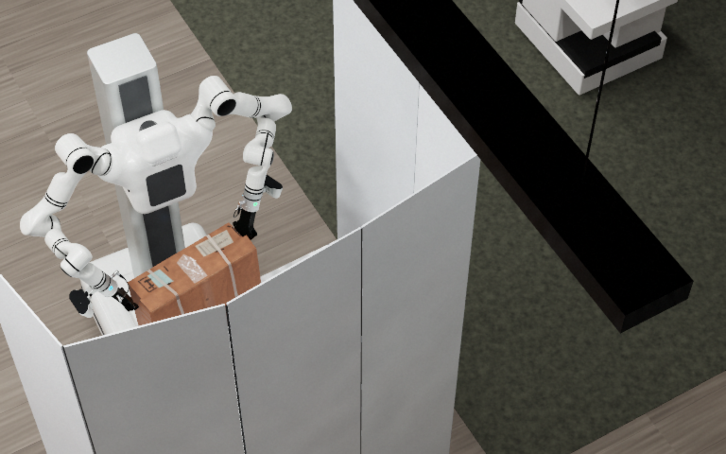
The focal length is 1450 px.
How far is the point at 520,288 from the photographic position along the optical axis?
5.679 m

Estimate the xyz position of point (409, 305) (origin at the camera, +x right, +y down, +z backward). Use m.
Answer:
(0.133, 0.222, -4.133)

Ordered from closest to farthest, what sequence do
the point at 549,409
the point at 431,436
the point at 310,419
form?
the point at 310,419, the point at 431,436, the point at 549,409

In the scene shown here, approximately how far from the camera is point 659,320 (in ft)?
18.351

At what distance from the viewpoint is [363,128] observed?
4606 millimetres

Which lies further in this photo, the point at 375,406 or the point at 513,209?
the point at 513,209

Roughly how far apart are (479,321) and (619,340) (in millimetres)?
537

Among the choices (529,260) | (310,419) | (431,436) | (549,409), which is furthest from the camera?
(529,260)

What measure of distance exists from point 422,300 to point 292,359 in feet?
1.521

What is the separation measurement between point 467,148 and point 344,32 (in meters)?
0.681

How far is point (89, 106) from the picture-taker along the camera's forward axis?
20.493 feet

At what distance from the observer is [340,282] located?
3.783 m

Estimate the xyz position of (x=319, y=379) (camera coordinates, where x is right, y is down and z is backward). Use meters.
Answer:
(-0.124, 0.430, -4.087)

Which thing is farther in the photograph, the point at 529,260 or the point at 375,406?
the point at 529,260

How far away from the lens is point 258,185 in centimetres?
448.5

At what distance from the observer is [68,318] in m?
5.593

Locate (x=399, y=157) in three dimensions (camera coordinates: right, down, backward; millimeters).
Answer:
(113, -215, -4504)

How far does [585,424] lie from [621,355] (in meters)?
0.339

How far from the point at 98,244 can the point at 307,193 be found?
869mm

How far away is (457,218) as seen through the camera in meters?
3.967

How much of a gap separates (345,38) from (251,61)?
6.818 ft

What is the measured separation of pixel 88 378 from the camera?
3.578 m
